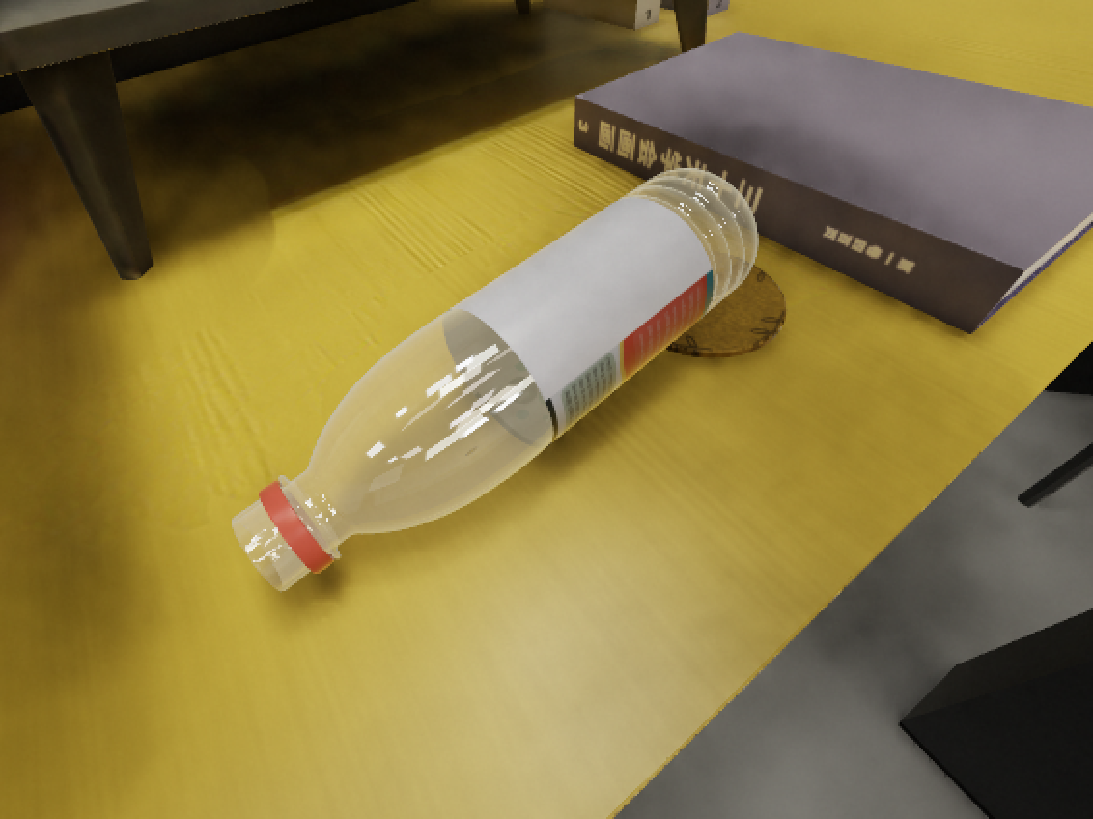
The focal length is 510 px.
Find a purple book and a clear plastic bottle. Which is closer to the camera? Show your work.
Purple book: pixel (916, 230), depth ≈ 22.1 cm
Clear plastic bottle: pixel (595, 315), depth ≈ 17.2 cm
Depths: 17.2 < 22.1
Closer: clear plastic bottle
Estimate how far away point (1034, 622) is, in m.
0.78
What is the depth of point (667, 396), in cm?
21.7
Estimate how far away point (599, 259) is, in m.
0.18
